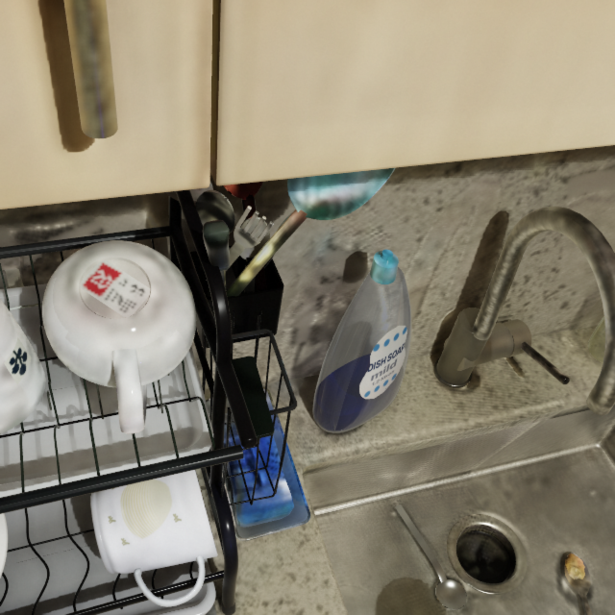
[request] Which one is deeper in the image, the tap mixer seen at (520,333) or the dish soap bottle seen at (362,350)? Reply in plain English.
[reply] From the camera's viewpoint, the farther of the dish soap bottle seen at (362,350) and the tap mixer seen at (520,333) is the tap mixer.
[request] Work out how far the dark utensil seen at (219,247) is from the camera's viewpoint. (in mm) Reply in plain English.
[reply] Seen from the camera, the dark utensil seen at (219,247) lies at a depth of 456mm.
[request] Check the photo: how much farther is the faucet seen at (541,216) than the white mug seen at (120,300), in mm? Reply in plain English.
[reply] The range offset of the faucet seen at (541,216) beyond the white mug seen at (120,300) is 235mm.
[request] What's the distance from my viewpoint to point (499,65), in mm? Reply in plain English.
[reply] The distance from the camera to point (499,65) is 303mm.
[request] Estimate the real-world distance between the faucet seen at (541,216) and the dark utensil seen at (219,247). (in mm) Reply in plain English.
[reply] The direct distance between the faucet seen at (541,216) and the dark utensil seen at (219,247) works out to 413mm.
